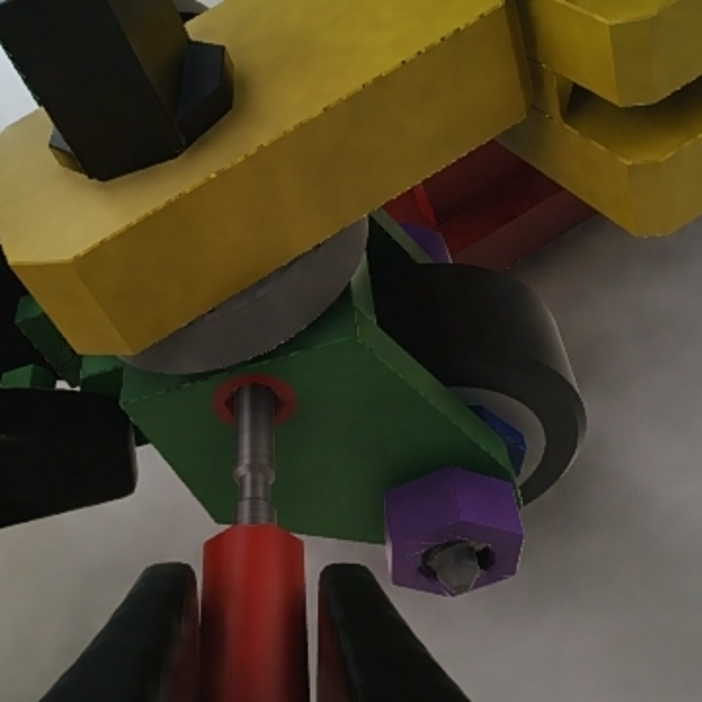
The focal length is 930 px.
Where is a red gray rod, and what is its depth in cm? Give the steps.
Pixel: (272, 621)
Endpoints: (202, 542), (303, 542)
Size in pixels = 303 − 202 = 101 px
Real size ≈ 1.3 cm
Depth = focal length × real size / size in pixels = 930 × 1.3 / 101 = 12.0 cm
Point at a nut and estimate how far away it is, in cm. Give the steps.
Pixel: (457, 513)
Endpoints: (384, 531), (524, 531)
Size in pixels = 524 − 384 = 140 px
Real size ≈ 2.3 cm
Depth = focal length × real size / size in pixels = 930 × 2.3 / 140 = 15.3 cm
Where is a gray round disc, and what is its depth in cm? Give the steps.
Pixel: (330, 270)
Endpoints: (159, 372), (362, 257)
Size in pixels = √((362 − 159)² + (372 − 257)²) = 233 px
Real size ≈ 3.4 cm
Depth = focal length × real size / size in pixels = 930 × 3.4 / 233 = 13.6 cm
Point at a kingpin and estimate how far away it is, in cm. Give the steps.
Pixel: (98, 80)
Endpoints: (33, 90), (233, 90)
Size in pixels = 233 − 33 = 200 px
Real size ≈ 2.6 cm
Depth = focal length × real size / size in pixels = 930 × 2.6 / 200 = 12.1 cm
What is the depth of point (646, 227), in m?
0.129
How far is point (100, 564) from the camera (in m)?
0.229
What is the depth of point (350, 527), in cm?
16.8
